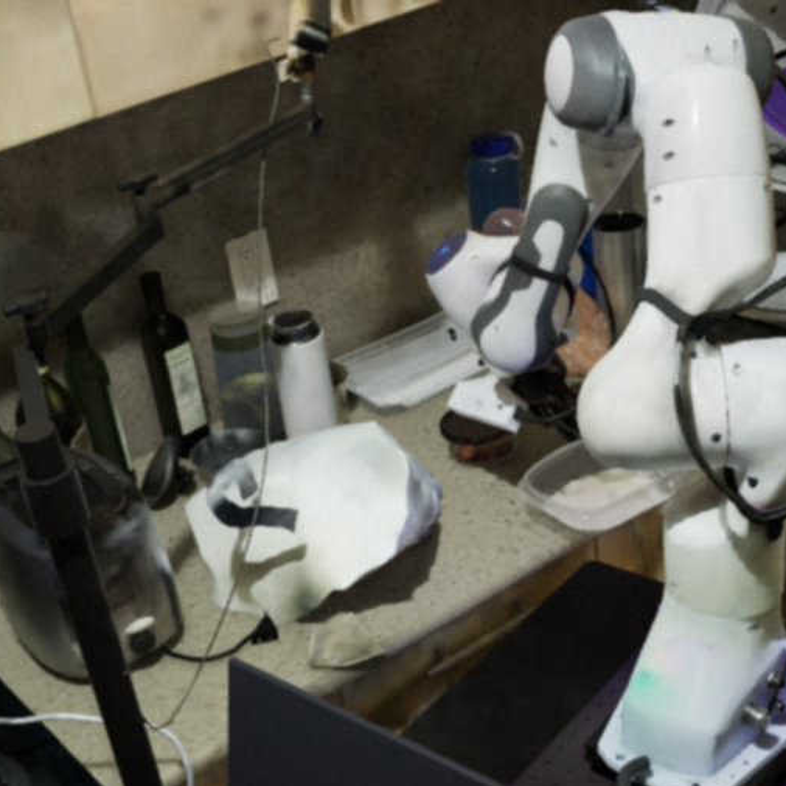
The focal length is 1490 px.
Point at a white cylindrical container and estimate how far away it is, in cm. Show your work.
Location: (292, 351)
Opposite edges: (275, 377), (328, 367)
Apparent span = √((328 − 275)² + (377 − 367)²) = 54 px
Physical span ≈ 7.3 cm
Depth = focal length × physical span ÷ apparent span = 1490 × 7.3 ÷ 54 = 201.4 cm
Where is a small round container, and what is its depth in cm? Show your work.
Location: (491, 459)
Opposite edges: (452, 457), (516, 445)
Apparent span = √((516 − 452)² + (457 − 445)²) = 65 px
Physical span ≈ 9.0 cm
Depth = focal length × physical span ÷ apparent span = 1490 × 9.0 ÷ 65 = 206.3 cm
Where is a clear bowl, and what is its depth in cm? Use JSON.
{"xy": [555, 474], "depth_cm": 192.2}
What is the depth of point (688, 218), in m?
1.27
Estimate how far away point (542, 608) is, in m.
1.75
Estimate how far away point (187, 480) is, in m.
2.03
